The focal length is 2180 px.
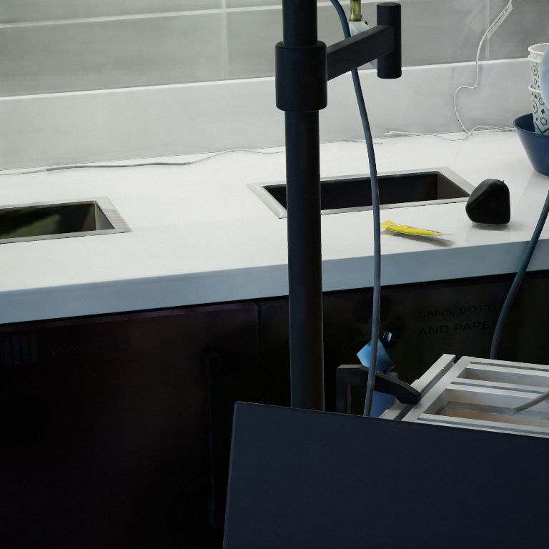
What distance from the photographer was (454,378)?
7.890 ft

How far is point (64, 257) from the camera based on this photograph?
265.5 centimetres

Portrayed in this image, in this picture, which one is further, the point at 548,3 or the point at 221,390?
the point at 548,3

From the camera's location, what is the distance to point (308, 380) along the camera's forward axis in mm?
2079

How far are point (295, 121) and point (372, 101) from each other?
120.8 centimetres

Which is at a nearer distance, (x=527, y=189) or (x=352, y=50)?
(x=352, y=50)

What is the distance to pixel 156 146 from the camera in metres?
3.139

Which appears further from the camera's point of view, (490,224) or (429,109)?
(429,109)

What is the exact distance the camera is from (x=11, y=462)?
259.1 centimetres

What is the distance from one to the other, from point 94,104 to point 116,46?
0.087 m

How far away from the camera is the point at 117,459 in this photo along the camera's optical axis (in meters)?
2.624

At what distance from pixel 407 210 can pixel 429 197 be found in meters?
0.210

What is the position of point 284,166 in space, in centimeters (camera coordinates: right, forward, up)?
(1.5, 307.5, 15.3)

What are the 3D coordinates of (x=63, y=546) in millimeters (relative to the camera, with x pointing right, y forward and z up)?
(-256, 2637, -329)

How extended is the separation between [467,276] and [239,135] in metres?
0.608

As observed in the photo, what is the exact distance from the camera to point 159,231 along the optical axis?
2757 millimetres

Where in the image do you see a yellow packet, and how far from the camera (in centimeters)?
[410, 231], 269.6 centimeters

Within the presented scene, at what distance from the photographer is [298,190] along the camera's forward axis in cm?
202.6
